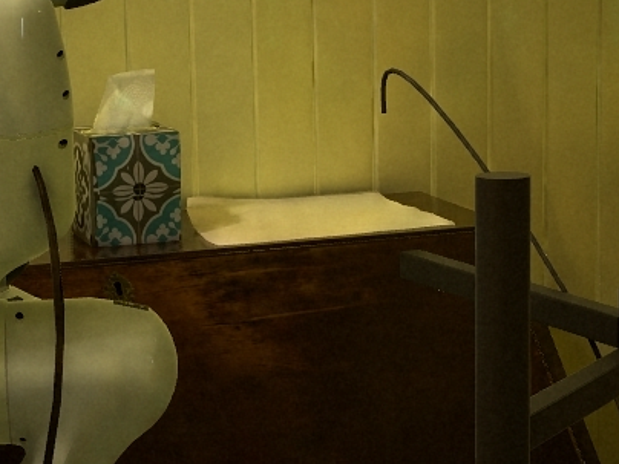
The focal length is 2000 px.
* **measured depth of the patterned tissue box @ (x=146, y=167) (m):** 2.32
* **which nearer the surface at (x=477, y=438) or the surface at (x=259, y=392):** surface at (x=477, y=438)
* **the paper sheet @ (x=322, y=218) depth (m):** 2.48
